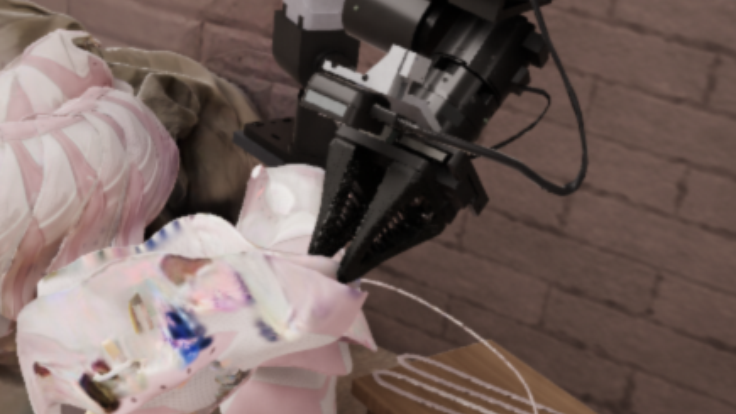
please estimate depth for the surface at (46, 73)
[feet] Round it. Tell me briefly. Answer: The surface at (46, 73) sits about 4 feet away.
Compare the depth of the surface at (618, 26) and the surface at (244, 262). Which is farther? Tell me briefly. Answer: The surface at (618, 26) is further.
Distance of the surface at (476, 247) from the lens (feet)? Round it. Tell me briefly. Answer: The surface at (476, 247) sits about 5 feet away.
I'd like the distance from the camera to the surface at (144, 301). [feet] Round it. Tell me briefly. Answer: I'd say 3 feet.
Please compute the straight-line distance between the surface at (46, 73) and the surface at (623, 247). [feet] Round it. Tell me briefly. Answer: Close to 2 feet.
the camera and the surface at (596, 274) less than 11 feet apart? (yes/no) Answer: Yes
